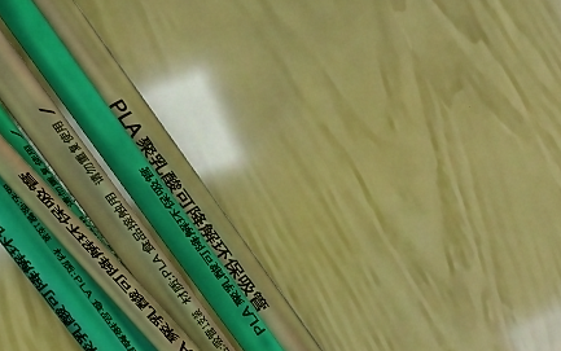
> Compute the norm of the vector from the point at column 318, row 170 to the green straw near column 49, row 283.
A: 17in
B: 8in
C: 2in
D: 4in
D: 4in
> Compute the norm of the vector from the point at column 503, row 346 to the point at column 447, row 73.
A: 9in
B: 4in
B: 4in
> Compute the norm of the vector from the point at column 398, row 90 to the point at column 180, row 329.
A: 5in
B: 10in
A: 5in
